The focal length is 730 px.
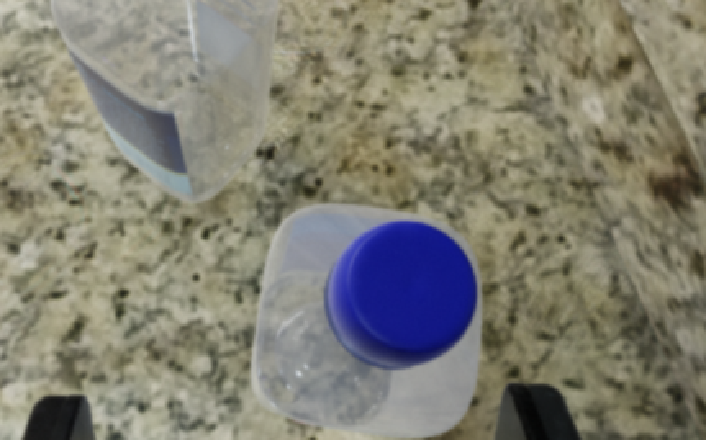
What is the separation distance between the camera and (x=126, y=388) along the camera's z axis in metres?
0.31

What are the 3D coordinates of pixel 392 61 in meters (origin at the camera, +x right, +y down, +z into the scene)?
(0.019, -0.080, 0.365)

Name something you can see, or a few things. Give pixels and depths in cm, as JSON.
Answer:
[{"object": "clear bottle", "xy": [182, 131], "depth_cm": 23.6}]

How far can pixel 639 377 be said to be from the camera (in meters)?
0.35

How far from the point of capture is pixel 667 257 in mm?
326

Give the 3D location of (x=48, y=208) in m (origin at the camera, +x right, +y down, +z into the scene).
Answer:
(-0.140, -0.005, 0.322)

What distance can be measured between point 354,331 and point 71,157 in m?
0.23

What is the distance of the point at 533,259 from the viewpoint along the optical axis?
0.35m

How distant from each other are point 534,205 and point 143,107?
0.21m

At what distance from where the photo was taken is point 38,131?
329mm

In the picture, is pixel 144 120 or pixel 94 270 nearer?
pixel 144 120

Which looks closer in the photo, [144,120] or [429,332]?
[429,332]

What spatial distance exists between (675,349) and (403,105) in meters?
0.16

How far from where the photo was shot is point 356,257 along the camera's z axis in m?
0.15

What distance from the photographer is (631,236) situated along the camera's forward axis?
34.6 cm

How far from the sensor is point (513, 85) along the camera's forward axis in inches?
14.65

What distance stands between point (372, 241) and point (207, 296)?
18.6 cm

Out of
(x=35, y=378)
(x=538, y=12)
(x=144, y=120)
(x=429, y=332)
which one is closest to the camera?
(x=429, y=332)
